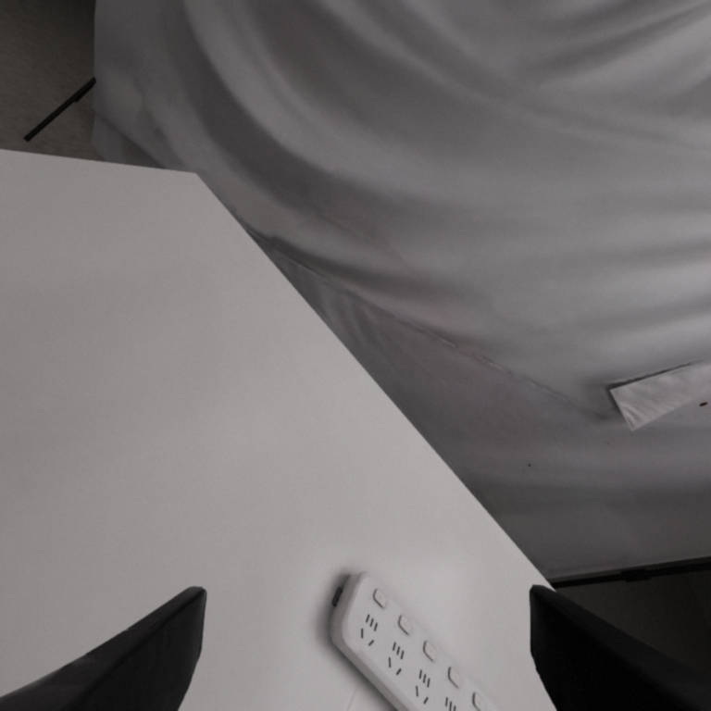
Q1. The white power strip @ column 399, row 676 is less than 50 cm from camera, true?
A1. Yes.

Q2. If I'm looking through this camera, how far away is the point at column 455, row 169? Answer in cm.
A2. 84.5

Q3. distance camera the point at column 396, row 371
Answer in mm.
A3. 1219

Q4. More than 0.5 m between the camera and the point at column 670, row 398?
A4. Yes.

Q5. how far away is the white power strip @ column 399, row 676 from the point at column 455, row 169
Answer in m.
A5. 1.000

